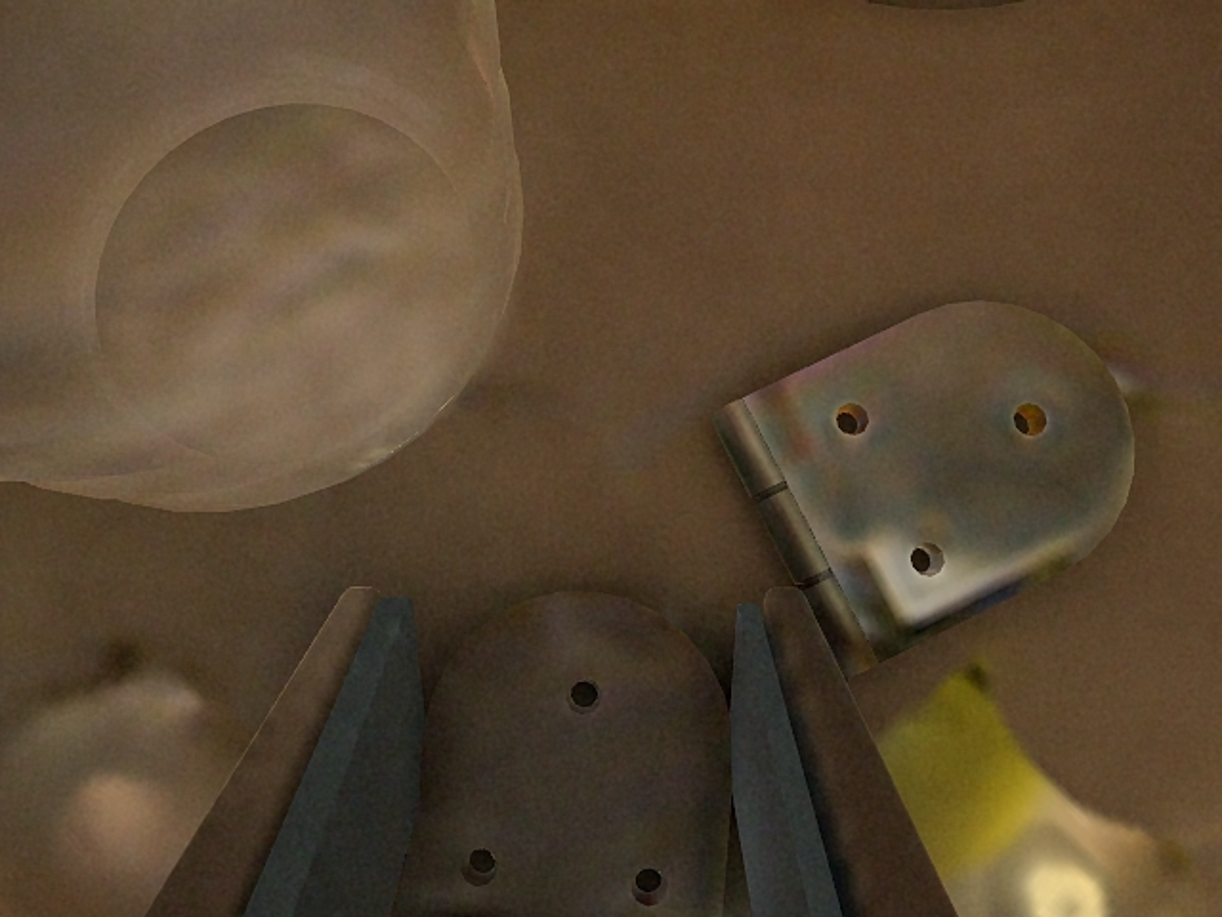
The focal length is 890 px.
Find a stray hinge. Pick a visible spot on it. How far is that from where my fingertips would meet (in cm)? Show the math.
Where the fingertips would meet: pixel (575, 680), depth ≈ 9.3 cm
Stray hinge: pixel (946, 425), depth ≈ 10.1 cm
Ahead = object depth - fingertip depth = 10.1 - 9.3 = 0.8 cm
Right of the fingertips ≈ 4.2 cm
Down from the fingertips ≈ -2.7 cm
Distance = √(ahead² + right² + down²) = √(0.8² + 4.2² + (-2.7)²) = 5.1 cm
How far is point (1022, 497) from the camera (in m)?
0.10
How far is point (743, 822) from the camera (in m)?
0.08
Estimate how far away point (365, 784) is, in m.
0.07
